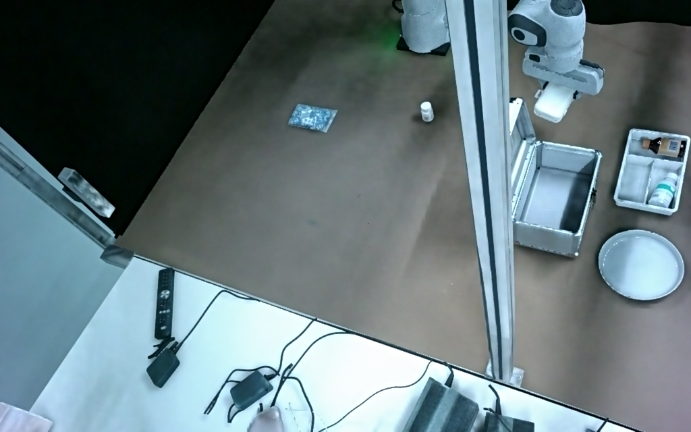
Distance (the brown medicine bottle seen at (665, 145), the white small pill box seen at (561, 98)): 0.29 m.
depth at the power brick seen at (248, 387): 1.49 m.
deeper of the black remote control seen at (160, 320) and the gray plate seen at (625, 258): The black remote control.
